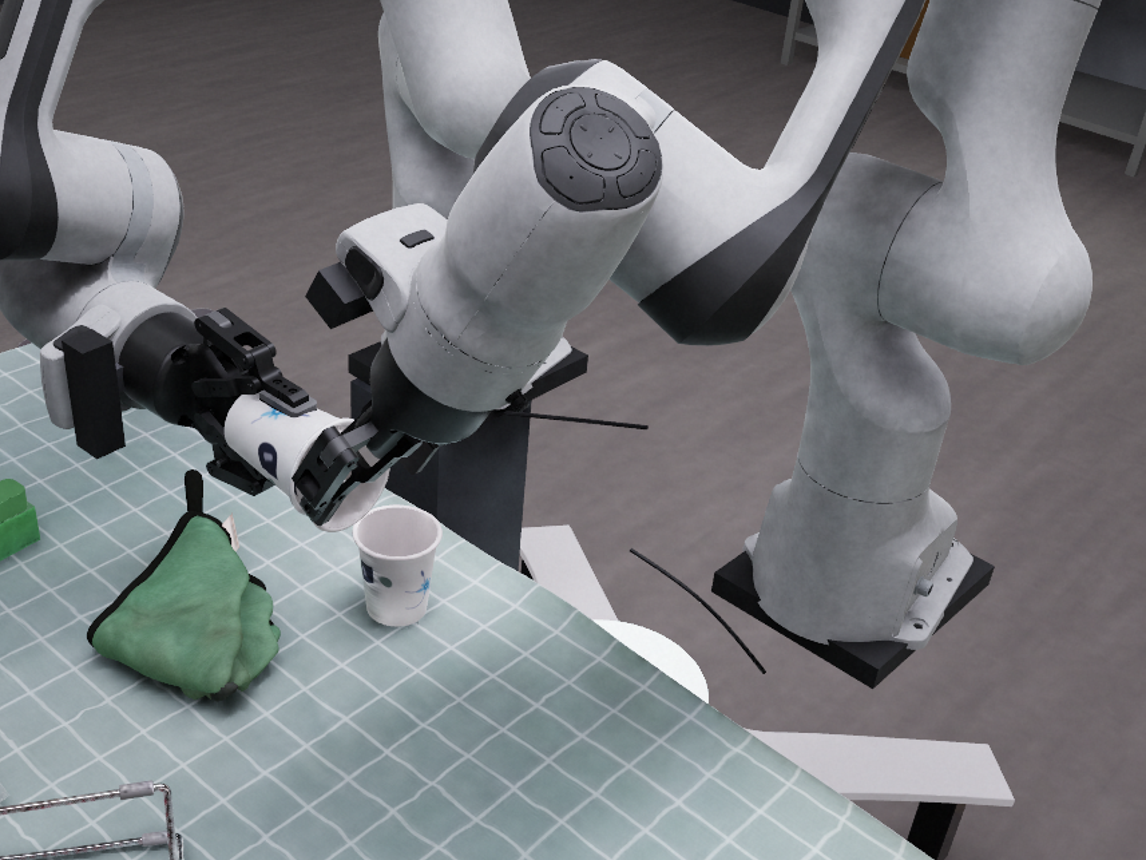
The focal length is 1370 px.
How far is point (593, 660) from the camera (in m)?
1.144
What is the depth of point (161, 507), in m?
1.276
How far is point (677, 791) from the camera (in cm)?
102.8
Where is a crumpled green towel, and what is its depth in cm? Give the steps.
Location: (181, 593)
Edges: (149, 563), (278, 643)
Apparent size = sqrt((278 - 149)**2 + (643 - 563)**2) = 152 px
Real size ~ 13.1 cm
Depth = focal length * real size / apparent size = 1370 * 13.1 / 152 = 118.1 cm
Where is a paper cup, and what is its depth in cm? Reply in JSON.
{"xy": [254, 425], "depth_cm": 94.2}
